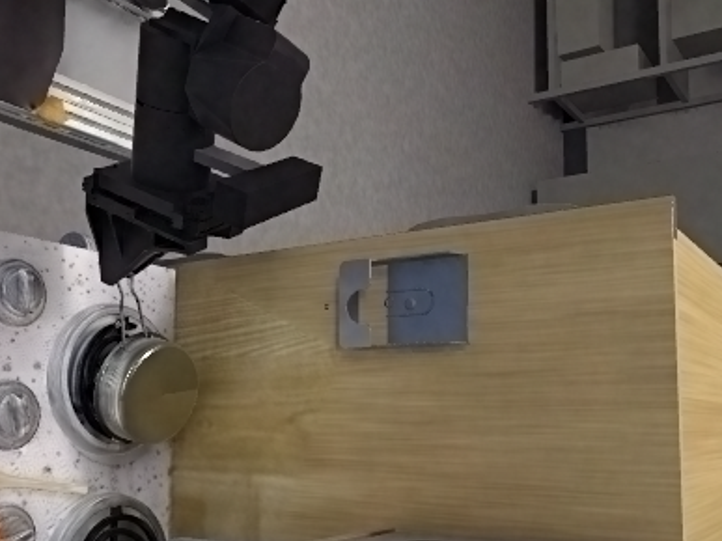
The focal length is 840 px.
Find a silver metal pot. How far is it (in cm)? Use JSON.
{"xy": [127, 392], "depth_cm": 67.4}
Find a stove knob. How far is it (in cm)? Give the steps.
Location: (28, 295)
Opposite edges: (21, 269), (21, 314)
Span in the image = 314 - 269 = 45 px
Real span ≈ 3.5 cm
Distance from the camera = focal length × real span / span in the image = 840 × 3.5 / 45 = 65.3 cm
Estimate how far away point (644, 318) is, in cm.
55.8
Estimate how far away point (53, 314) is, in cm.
69.0
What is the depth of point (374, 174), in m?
2.340
